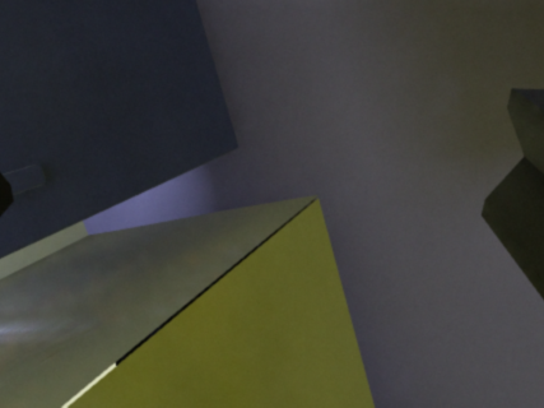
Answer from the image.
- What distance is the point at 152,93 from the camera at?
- approx. 782mm
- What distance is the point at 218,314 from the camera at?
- approx. 690mm
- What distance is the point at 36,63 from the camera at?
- approx. 614mm
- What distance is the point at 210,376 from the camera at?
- approx. 659mm
